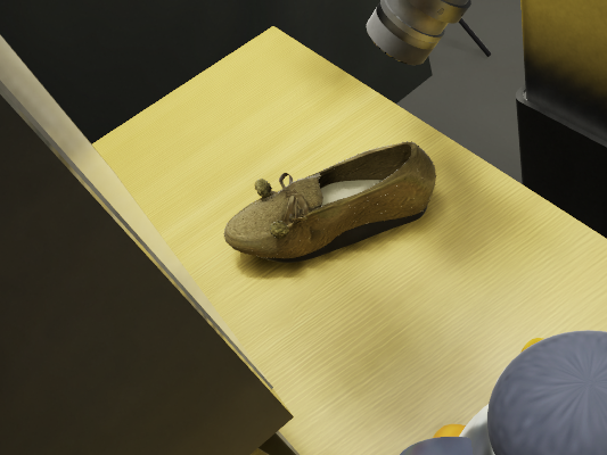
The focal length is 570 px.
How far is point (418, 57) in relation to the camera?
1.459 ft

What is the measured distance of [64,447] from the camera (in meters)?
0.295

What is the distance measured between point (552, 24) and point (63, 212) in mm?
537

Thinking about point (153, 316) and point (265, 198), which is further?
point (265, 198)

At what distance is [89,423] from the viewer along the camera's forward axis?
0.973 ft

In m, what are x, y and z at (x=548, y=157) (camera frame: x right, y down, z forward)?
(0.307, -0.088, 0.715)

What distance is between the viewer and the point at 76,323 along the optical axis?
259mm

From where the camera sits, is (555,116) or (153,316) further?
(555,116)

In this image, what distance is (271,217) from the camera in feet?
2.008

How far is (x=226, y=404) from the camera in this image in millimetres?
354

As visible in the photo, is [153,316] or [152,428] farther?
[152,428]

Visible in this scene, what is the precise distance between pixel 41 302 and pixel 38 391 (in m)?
0.053

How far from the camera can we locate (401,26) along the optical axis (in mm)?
425

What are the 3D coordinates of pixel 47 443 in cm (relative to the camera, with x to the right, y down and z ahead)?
(-13.0, 11.0, 28.7)

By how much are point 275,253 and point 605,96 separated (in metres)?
0.376

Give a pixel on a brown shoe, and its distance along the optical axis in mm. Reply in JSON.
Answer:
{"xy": [407, 176], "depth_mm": 572}

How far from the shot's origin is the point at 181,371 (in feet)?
1.035

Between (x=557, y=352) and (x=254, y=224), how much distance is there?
1.283 feet
